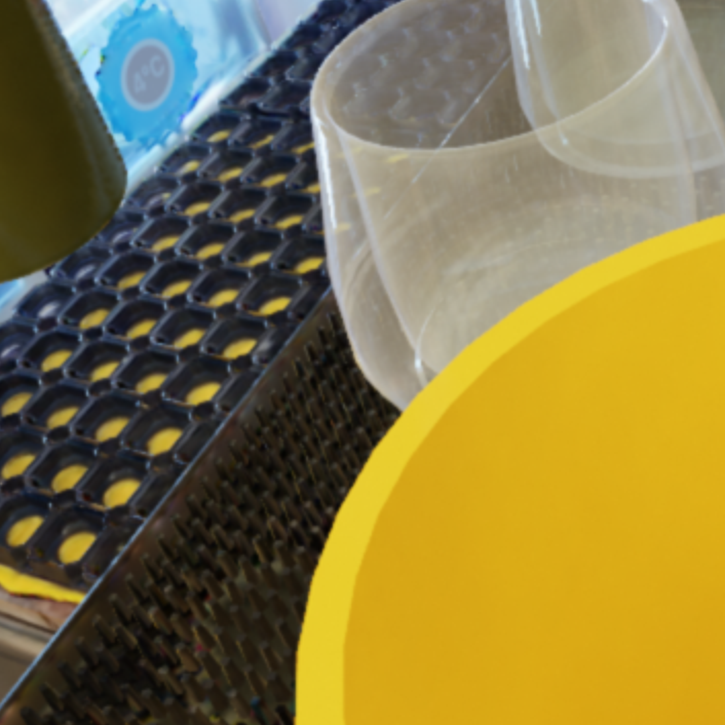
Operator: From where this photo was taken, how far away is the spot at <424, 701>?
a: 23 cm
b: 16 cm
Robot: b
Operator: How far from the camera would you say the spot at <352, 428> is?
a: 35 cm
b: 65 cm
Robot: a
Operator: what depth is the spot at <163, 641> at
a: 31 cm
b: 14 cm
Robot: a
